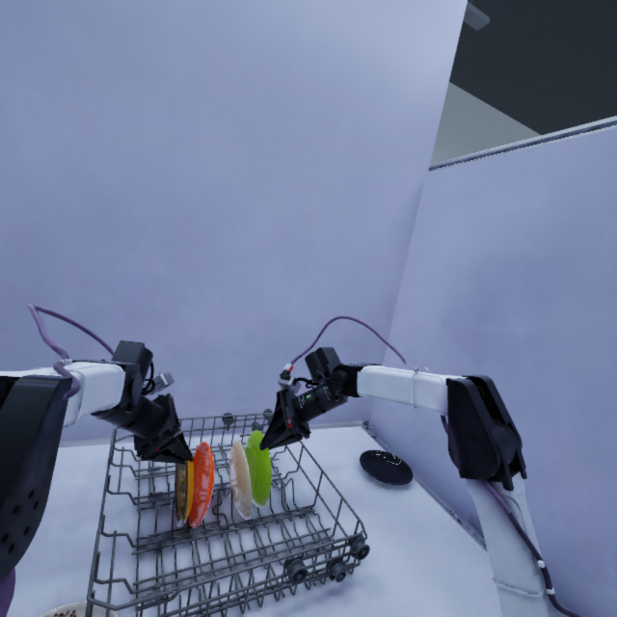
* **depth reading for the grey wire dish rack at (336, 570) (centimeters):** 53.6
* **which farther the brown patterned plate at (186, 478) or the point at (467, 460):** brown patterned plate at (186, 478)
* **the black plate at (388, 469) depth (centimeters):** 92.5
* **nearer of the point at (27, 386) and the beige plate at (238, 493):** point at (27, 386)
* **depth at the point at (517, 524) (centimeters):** 38.0
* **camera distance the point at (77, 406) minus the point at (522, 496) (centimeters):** -9.6
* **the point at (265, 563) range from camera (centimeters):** 47.8
